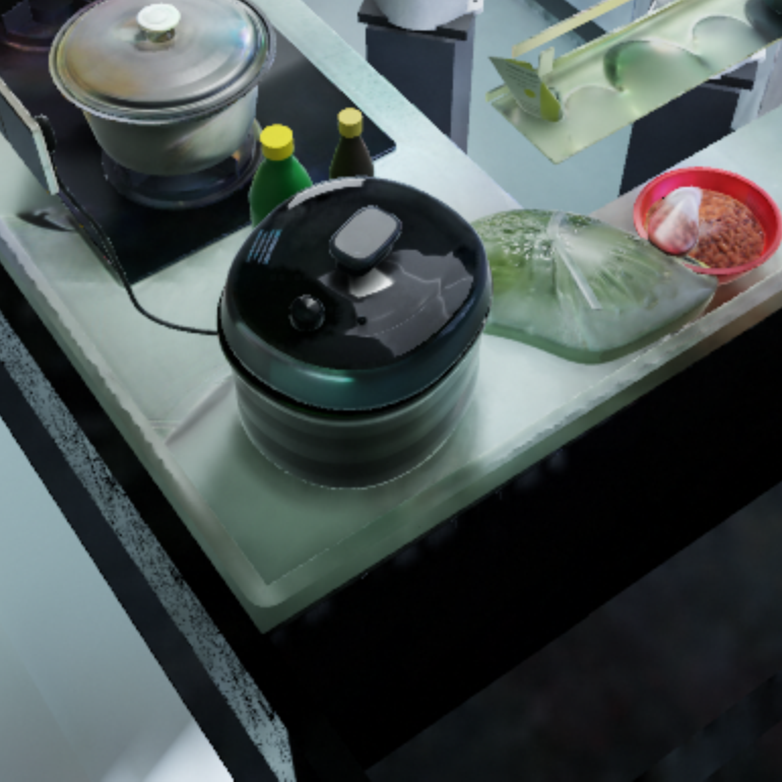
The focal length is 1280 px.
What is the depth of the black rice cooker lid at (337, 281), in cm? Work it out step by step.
Physical span ≈ 26.4 cm
Endpoints: (256, 227), (456, 361)
Span in pixels = sqrt((456 - 256)^2 + (361 - 227)^2) = 241 px
Distance from the camera = focal length * physical span / span in pixels = 1280 * 26.4 / 241 = 140.2 cm
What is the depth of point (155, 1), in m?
1.682
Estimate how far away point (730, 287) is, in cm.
161.3
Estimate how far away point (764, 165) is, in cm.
173.6
